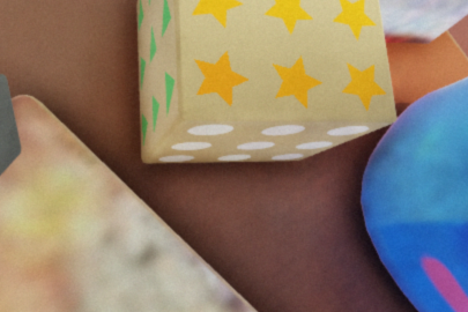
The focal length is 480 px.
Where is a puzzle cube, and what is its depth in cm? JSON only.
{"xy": [244, 83], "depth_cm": 10.1}
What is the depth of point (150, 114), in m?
0.127
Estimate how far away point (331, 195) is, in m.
0.162
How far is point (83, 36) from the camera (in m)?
0.146
